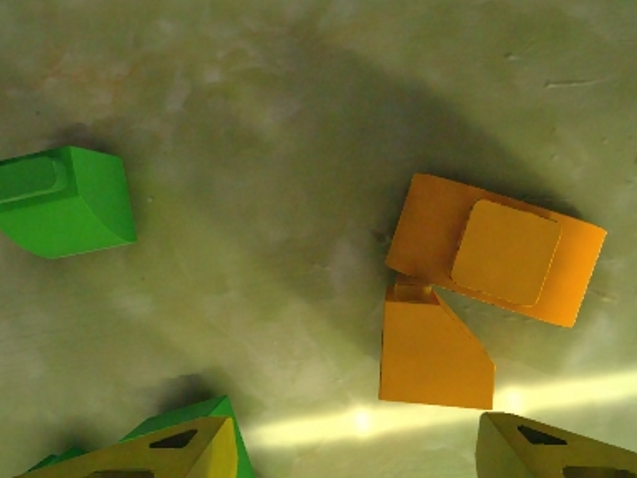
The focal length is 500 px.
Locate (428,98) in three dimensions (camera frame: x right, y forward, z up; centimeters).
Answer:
(3.8, 16.7, 4.8)

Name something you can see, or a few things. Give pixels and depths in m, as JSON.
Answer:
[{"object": "green toy brick", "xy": [63, 181], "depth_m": 0.156}, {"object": "orange toy brick", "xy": [450, 362], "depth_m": 0.138}]

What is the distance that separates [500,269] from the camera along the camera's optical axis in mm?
142

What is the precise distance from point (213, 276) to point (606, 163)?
0.140m

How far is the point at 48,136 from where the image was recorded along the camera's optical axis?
19.0cm

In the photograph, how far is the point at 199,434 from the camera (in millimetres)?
82

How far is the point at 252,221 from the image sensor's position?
0.179 metres

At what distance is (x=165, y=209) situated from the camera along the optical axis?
0.184 meters

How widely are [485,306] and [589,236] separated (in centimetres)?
4.0

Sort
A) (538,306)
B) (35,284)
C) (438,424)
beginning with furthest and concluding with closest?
(35,284), (438,424), (538,306)

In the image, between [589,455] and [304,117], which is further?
[304,117]

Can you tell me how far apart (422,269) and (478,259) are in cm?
1.8

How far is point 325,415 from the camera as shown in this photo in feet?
0.582

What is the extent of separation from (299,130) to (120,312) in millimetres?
95

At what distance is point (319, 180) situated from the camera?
0.174 metres

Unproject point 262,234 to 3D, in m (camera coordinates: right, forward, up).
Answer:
(-0.020, 0.178, 0.001)

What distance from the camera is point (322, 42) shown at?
6.78 inches

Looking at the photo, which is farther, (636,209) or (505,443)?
(636,209)
